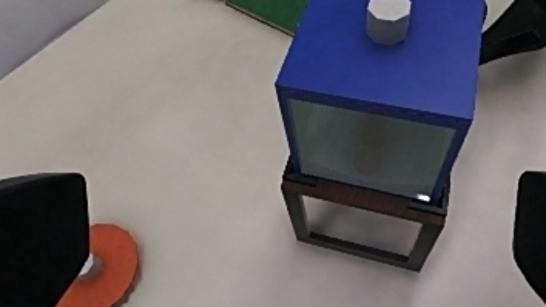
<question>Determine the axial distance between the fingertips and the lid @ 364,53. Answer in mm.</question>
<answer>103 millimeters.</answer>
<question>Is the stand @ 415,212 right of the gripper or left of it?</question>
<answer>Right.</answer>
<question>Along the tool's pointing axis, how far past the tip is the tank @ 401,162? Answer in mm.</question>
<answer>112 millimeters.</answer>
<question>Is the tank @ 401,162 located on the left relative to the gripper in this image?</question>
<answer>No.</answer>
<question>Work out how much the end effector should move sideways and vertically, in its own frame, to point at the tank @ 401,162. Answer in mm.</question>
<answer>Right: 49 millimeters / down: 22 millimeters.</answer>
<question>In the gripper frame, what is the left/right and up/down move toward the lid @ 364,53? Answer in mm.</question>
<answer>Right: 27 millimeters / up: 32 millimeters.</answer>
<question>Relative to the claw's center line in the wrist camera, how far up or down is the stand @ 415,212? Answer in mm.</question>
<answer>Down: 57 millimeters.</answer>
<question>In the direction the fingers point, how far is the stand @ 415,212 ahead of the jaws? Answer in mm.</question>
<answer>133 millimeters.</answer>
